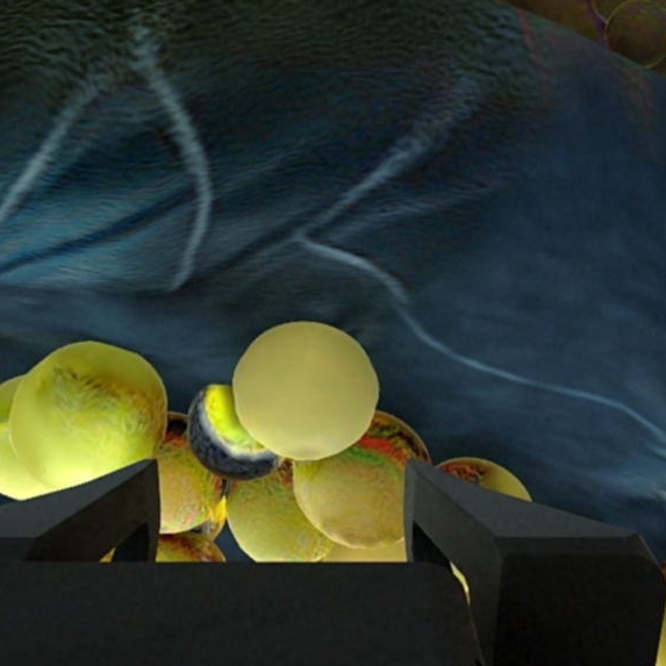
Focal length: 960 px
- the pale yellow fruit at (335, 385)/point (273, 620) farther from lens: the pale yellow fruit at (335, 385)
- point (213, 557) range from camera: 28.0 centimeters
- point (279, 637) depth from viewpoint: 10.3 centimeters
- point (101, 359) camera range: 22.3 centimeters
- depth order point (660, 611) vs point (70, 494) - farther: point (70, 494)
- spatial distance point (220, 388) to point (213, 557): 6.5 centimeters
